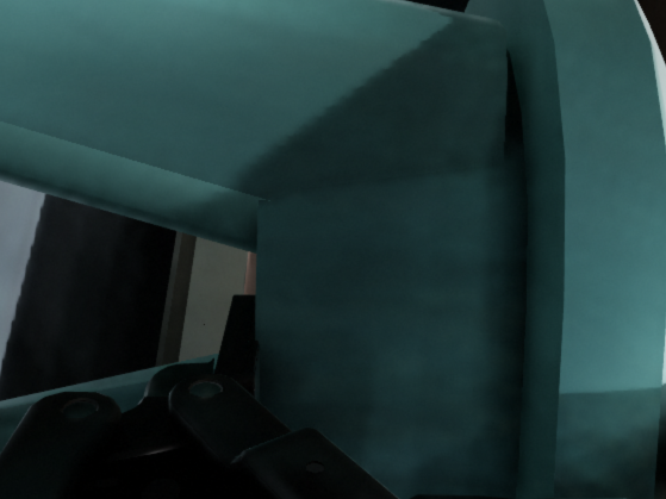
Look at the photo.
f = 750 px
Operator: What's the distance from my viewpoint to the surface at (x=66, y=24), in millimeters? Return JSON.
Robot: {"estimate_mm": 128}
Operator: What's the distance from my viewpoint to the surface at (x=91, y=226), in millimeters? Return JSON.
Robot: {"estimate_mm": 574}
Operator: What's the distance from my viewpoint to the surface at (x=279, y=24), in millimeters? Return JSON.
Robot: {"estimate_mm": 133}
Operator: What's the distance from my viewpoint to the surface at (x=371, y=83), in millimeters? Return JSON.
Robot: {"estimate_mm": 137}
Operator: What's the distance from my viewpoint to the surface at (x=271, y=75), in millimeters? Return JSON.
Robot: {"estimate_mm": 134}
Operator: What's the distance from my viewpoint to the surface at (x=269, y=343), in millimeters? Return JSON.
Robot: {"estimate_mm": 136}
